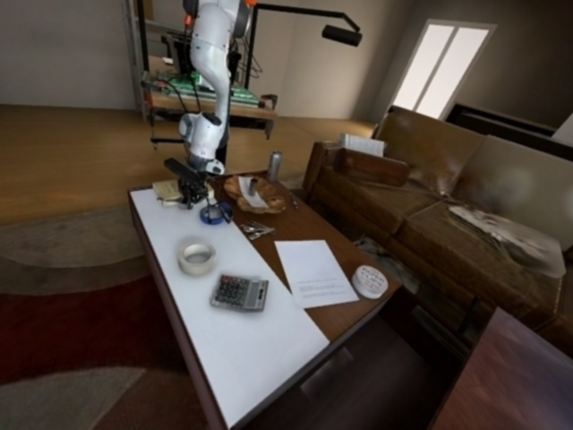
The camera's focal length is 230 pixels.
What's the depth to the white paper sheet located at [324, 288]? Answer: 755 mm
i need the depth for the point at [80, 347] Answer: 799 mm
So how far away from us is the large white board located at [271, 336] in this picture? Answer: 590 mm
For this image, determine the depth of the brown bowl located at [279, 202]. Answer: 1033 mm
